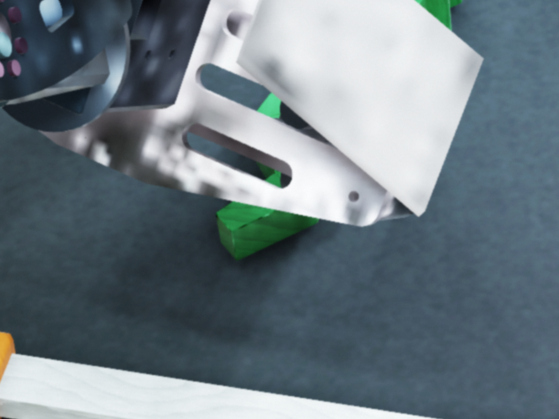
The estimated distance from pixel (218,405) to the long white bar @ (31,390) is 5.0 cm.
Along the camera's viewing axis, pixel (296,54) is 69.6 cm out.
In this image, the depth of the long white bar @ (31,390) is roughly 76.8 cm.
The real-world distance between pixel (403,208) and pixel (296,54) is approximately 4.9 cm.
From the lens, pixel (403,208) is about 71.4 cm away.
